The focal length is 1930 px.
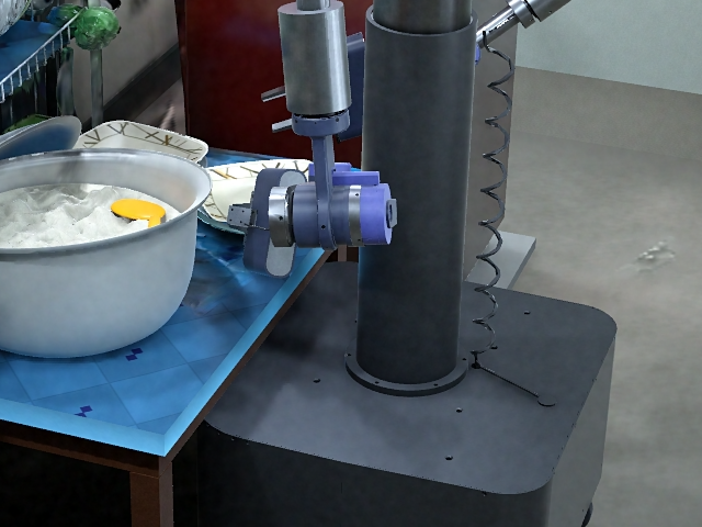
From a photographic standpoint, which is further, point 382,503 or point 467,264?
point 467,264

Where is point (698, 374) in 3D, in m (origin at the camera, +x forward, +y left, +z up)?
(3.764, -0.677, -0.217)

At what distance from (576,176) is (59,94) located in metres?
1.515

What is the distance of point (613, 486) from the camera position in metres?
3.424

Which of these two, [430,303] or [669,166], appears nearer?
[430,303]

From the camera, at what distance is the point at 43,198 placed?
295.5cm

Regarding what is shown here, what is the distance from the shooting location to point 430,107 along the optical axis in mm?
2714

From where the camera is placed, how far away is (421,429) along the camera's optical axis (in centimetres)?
284.7

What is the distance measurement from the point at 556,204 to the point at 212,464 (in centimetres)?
172.2

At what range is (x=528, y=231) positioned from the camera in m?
4.280

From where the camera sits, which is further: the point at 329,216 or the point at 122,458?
the point at 122,458

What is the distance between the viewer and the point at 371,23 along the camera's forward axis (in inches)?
106.37

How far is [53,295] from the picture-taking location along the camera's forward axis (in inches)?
104.66

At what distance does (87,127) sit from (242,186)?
1373 mm

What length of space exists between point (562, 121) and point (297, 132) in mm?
2589

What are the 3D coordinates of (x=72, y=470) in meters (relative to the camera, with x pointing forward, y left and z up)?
(3.425, 0.495, -0.368)

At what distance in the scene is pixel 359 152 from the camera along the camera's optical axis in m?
3.578

